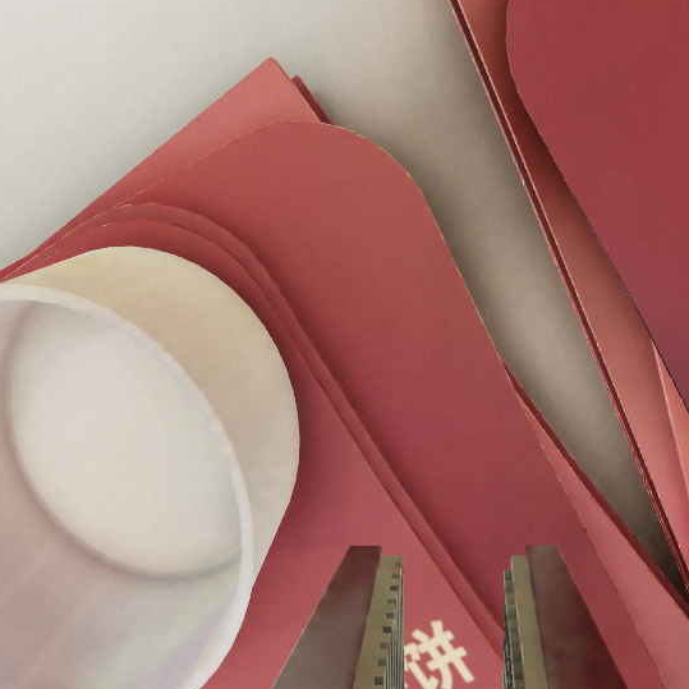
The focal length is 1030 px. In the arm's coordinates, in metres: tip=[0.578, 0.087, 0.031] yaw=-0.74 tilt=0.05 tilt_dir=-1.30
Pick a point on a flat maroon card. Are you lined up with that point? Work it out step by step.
Flat maroon card: pixel (505, 491)
Where the gripper would land: (440, 444)
Error right in the picture ≈ 0.016 m
Error up in the picture ≈ -0.011 m
Picture right, in the arm's axes = (cos(yaw), sin(yaw)) = (cos(-0.74), sin(-0.74)) = (0.738, -0.674)
Picture up, in the arm's axes = (-sin(yaw), cos(yaw)) = (0.674, 0.738)
Move = error right × picture right + error up × picture up = 0.016 × (0.738, -0.674) + (-0.011) × (0.674, 0.738) = (0.004, -0.019) m
New position = tip + move = (0.578, 0.087) + (0.004, -0.019) = (0.582, 0.068) m
Distance to move = √(0.004² + (-0.019)²) = 0.019 m
Lined up (within 0.02 m)? 0.019 < 0.02, so yes
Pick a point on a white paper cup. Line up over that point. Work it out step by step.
White paper cup: pixel (85, 532)
Where the gripper would land: (440, 444)
Error right in the picture ≈ -0.084 m
Error up in the picture ≈ -0.024 m
Picture right, in the arm's axes = (cos(yaw), sin(yaw)) = (cos(-0.74), sin(-0.74)) = (0.738, -0.674)
Picture up, in the arm's axes = (-sin(yaw), cos(yaw)) = (0.674, 0.738)
Move = error right × picture right + error up × picture up = -0.084 × (0.738, -0.674) + (-0.024) × (0.674, 0.738) = (-0.078, 0.039) m
New position = tip + move = (0.578, 0.087) + (-0.078, 0.039) = (0.500, 0.126) m
Distance to move = √((-0.078)² + 0.039²) = 0.087 m
Lined up before the move (within 0.02 m)? 0.087 ≥ 0.02, so no
